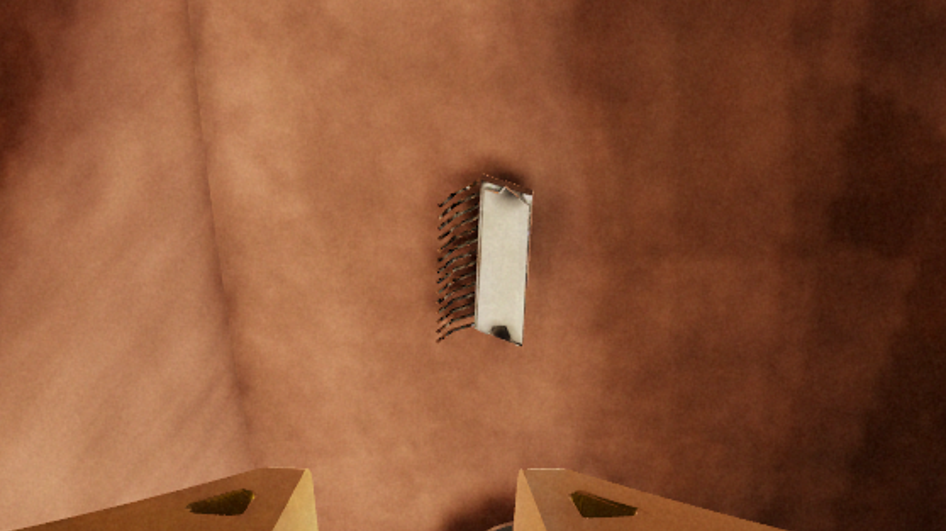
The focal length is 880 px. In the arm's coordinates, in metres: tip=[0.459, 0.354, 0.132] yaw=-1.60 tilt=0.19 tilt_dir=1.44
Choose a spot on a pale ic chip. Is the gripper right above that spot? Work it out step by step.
Pale ic chip: at (511, 245)
Spot straight below the gripper: (499, 223)
Error right in the image ≈ 0.002 m
Error up in the image ≈ -0.004 m
Image right, in the arm's axes = (cos(yaw), sin(yaw)) = (cos(-1.60), sin(-1.60)) = (-0.029, -1.000)
Image up, in the arm's axes = (-sin(yaw), cos(yaw)) = (1.000, -0.029)
Move = error right × image right + error up × image up = 0.002 × (-0.029, -1.000) + (-0.004) × (1.000, -0.029) = (-0.004, -0.002) m
Goal = tip + move = (0.459, 0.354) + (-0.004, -0.002) = (0.455, 0.352) m
Length of the move = √((-0.004)² + (-0.002)²) = 0.004 m
Lined up (within 0.02 m)? 0.004 < 0.02, so yes
